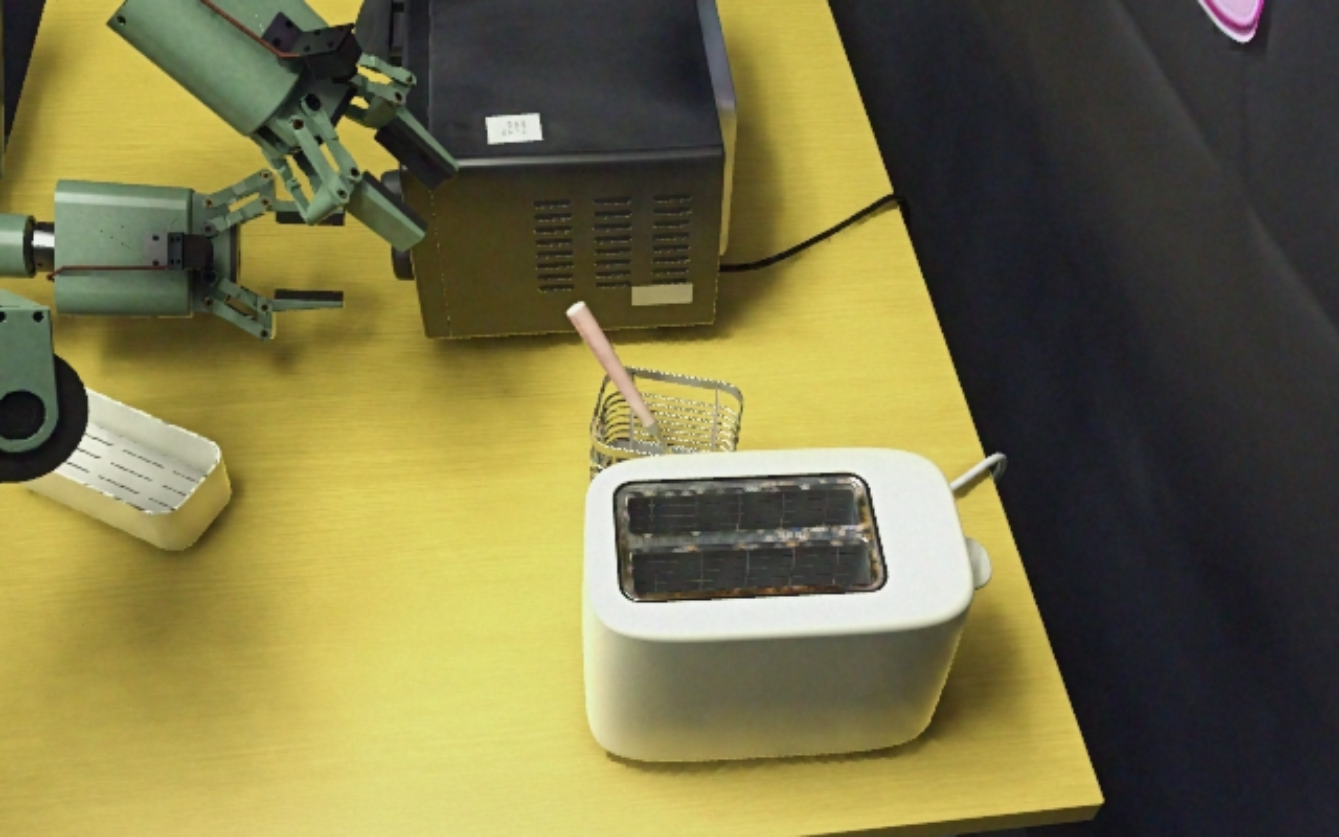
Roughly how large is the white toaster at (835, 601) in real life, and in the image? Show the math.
Actual span ≈ 22.2 cm
Edges: (583, 611), (974, 596)
Span in pixels = sqrt((974 - 583)^2 + (611 - 596)^2) = 391 px
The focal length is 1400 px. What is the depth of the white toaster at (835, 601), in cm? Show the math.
Depth = focal length * actual span / span in pixels = 1400 * 22.2 / 391 = 79.5 cm
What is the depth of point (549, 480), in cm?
104.1
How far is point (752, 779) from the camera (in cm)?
89.4
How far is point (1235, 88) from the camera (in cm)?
91.3
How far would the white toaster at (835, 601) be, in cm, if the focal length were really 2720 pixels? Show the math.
Depth = focal length * actual span / span in pixels = 2720 * 22.2 / 391 = 154.4 cm
